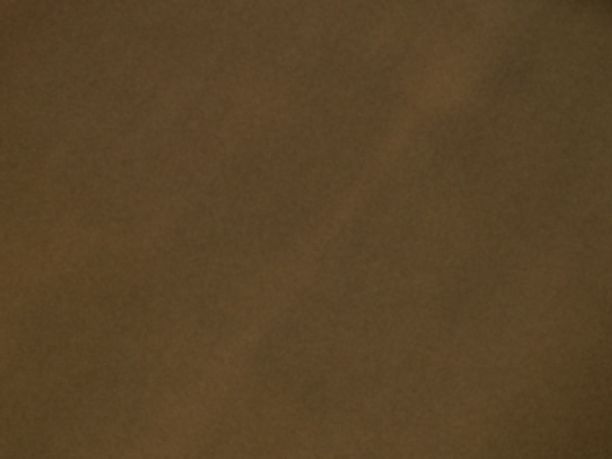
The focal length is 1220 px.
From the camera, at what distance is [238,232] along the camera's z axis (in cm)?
14.5

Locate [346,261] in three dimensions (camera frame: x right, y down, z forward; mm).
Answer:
(5, 4, 144)

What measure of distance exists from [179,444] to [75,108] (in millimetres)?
45

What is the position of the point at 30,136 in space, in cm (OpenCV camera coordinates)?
(-3.4, -1.1, 14.9)

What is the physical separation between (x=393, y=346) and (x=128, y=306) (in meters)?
0.031

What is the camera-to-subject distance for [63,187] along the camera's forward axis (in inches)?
5.78

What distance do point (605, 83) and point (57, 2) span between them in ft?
0.230

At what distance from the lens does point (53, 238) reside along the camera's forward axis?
144 millimetres

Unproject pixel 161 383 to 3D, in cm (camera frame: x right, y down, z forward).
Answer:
(-1.6, 1.7, 13.7)

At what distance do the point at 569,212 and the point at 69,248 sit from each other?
60mm

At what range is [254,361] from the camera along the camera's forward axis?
0.138 metres

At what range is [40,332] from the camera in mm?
139

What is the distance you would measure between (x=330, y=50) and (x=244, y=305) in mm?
36

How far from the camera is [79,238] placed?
144 mm

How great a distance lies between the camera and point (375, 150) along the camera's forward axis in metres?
0.150

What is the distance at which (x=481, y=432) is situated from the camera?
0.445ft

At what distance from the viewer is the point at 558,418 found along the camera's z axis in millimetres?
136

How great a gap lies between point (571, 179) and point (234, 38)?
4.6 cm
